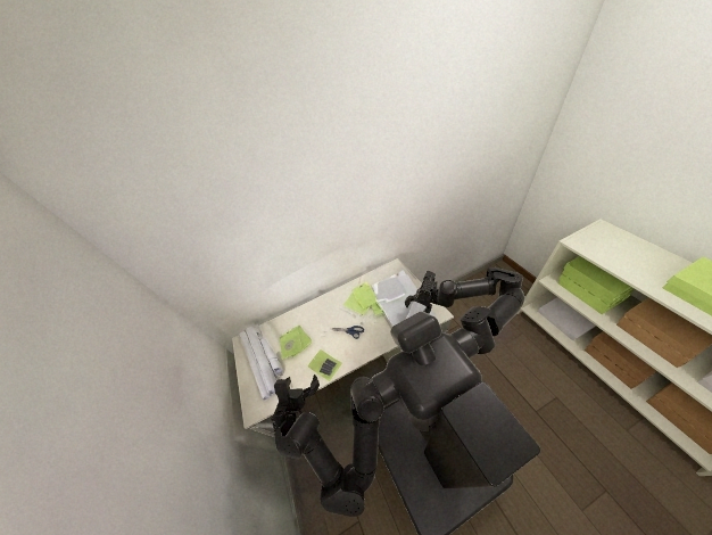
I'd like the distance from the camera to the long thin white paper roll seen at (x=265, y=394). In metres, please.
1.25
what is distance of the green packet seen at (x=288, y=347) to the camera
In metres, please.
1.41
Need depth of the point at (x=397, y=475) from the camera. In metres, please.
1.37
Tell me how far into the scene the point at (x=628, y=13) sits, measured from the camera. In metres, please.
1.18
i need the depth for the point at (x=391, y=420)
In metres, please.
1.54
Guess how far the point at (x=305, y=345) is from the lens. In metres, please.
1.41
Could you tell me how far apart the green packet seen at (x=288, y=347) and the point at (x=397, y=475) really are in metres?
0.91
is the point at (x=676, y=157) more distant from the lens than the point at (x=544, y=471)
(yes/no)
No.
